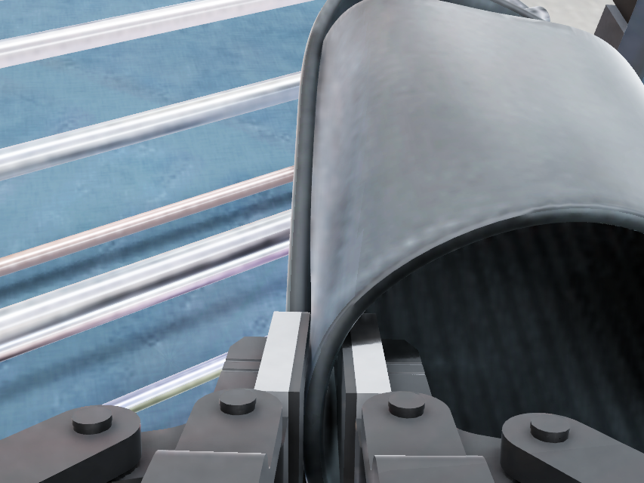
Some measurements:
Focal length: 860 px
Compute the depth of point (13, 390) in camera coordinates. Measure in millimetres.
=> Roughly 437 mm.
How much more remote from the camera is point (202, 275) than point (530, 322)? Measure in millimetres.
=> Roughly 268 mm.
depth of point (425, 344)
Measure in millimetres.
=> Roughly 187 mm.
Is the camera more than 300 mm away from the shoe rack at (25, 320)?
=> No.
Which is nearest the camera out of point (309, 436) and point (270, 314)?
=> Point (309, 436).
